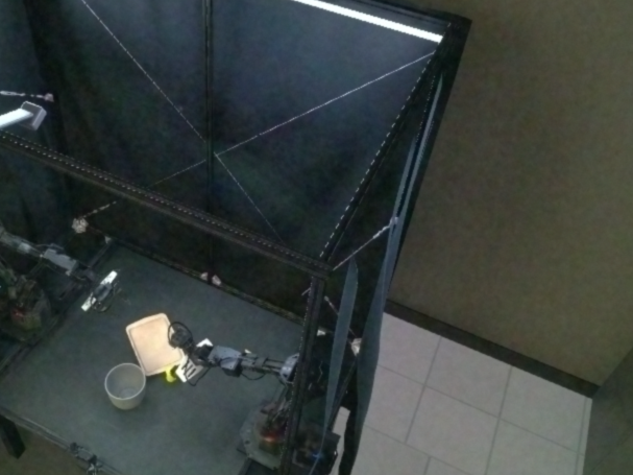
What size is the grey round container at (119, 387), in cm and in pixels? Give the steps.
Physical size ~ 13.8 cm
Edge pixels: (125, 363), (125, 408)
Apparent size = 408 - 363 = 45 px
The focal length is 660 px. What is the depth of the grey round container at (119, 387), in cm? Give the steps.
Distance from the camera = focal length * physical size / apparent size = 660 * 13.8 / 45 = 202.4 cm
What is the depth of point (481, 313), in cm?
306.4
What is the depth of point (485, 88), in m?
2.344
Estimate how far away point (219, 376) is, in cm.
221.4
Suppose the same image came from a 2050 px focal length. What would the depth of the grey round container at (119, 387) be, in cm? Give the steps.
Distance from the camera = focal length * physical size / apparent size = 2050 * 13.8 / 45 = 628.7 cm
